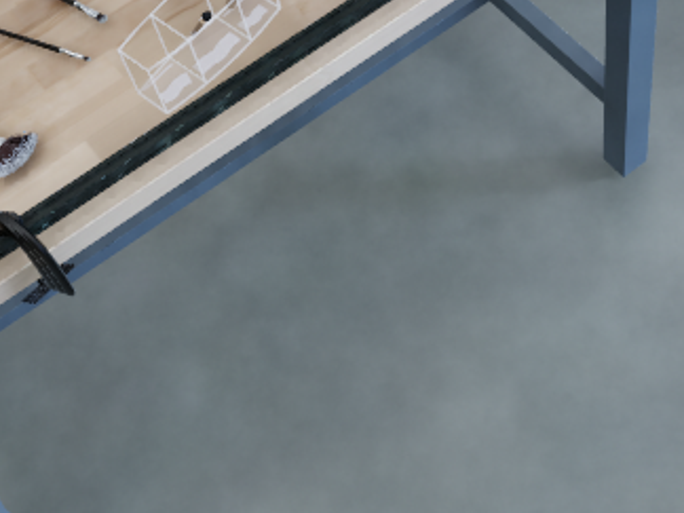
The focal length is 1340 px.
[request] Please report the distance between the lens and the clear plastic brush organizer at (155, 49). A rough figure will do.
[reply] The depth is 1.4 m.
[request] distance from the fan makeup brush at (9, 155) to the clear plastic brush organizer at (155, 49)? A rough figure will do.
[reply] Estimated: 0.2 m.
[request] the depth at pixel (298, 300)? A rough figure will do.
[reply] Pixel (298, 300) sits about 2.1 m away.
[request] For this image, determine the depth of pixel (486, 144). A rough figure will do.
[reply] Depth: 2.2 m.
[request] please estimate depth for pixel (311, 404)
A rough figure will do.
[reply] Depth: 2.0 m.
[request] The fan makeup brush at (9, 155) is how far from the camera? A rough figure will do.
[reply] Looks like 1.4 m.
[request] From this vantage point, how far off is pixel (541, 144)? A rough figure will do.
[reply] 2.2 m or so.
